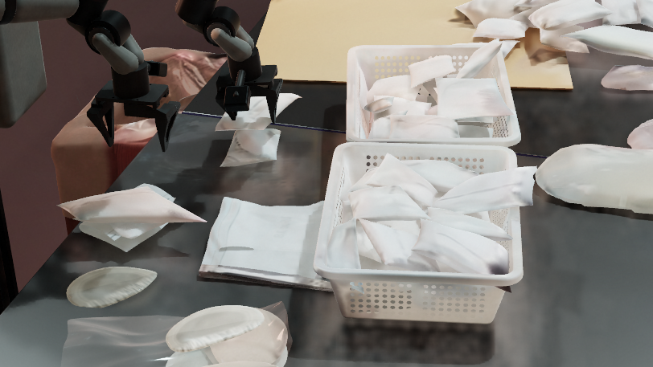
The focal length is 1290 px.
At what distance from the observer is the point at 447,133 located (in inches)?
89.07

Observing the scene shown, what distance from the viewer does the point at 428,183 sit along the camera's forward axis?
6.931 feet

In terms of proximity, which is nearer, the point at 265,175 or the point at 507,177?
the point at 507,177

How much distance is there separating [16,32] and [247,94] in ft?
1.354

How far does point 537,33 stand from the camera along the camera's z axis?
112.83 inches

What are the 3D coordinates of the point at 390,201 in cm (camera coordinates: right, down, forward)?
(10.0, 2.8, 201.3)

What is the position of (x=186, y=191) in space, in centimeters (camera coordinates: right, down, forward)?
(-24.9, 1.4, 231.3)

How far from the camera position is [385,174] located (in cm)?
208.1

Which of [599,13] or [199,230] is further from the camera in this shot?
[599,13]

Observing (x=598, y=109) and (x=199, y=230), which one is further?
(x=598, y=109)

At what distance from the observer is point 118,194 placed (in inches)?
85.27

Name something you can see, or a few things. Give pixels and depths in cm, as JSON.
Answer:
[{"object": "white plastic basket", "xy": [492, 298], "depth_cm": 190.6}, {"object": "white envelope", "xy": [256, 226], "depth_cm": 217.2}]

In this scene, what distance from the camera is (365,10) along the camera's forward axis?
300.0 centimetres

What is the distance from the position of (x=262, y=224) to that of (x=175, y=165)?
0.296 meters

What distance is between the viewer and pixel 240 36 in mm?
2275

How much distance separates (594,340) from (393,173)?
419 mm

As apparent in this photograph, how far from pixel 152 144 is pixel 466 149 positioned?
2.066 ft

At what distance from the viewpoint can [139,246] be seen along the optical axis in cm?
216.0
